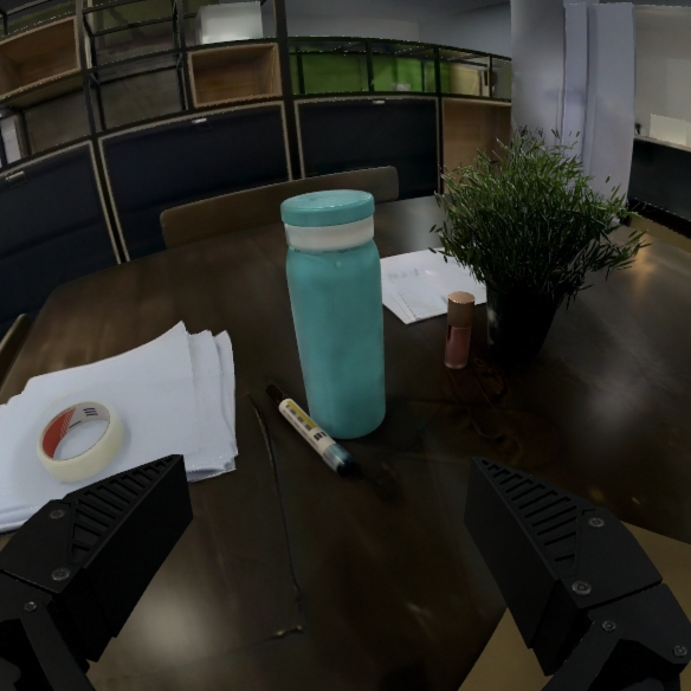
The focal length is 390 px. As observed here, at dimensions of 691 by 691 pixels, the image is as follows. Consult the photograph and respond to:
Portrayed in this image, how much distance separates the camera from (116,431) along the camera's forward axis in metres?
0.32

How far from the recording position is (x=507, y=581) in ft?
0.29

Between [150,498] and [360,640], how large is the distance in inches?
6.69

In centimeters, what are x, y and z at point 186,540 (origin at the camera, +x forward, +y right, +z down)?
(25.1, -11.8, 14.5)

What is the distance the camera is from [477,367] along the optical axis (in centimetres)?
40.7

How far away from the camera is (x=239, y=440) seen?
0.34 m

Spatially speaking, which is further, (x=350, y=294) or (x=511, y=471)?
(x=350, y=294)

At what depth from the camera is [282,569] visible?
0.764 ft

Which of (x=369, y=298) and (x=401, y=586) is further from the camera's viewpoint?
(x=369, y=298)

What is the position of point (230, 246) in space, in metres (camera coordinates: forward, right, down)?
(0.832, -0.258, -0.220)

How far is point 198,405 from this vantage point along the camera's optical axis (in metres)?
0.37

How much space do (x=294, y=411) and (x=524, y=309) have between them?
0.24m

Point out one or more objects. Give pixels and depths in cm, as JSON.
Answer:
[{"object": "green potted plant", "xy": [518, 309], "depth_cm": 36.3}, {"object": "marker", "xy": [301, 419], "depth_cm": 33.6}, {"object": "pink lip gloss tube", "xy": [457, 350], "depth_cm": 39.2}, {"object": "teal water bottle", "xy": [352, 303], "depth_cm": 26.4}, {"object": "masking tape roll", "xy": [56, 432], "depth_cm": 32.4}]

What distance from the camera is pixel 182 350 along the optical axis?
444 mm

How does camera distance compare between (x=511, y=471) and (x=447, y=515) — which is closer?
(x=511, y=471)

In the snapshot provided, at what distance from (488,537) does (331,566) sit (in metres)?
0.16

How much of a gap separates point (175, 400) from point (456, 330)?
0.29m

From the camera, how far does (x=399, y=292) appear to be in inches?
22.28
